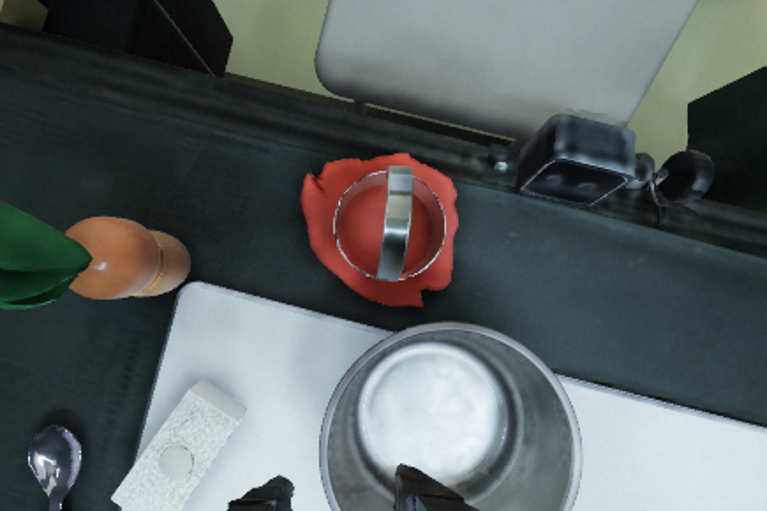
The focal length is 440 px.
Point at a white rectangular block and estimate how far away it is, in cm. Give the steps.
Location: (200, 444)
Endpoints: (155, 436), (206, 473)
Apparent size = sqrt((206 - 155)^2 + (473 - 436)^2) = 63 px
True size ≈ 3.3 cm
Depth = focal length * true size / apparent size = 440 * 3.3 / 63 = 23.0 cm
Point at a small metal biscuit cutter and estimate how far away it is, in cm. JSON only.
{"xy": [388, 259], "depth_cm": 18.6}
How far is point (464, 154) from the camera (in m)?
0.267
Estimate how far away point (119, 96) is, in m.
0.271
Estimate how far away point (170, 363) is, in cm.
25.6
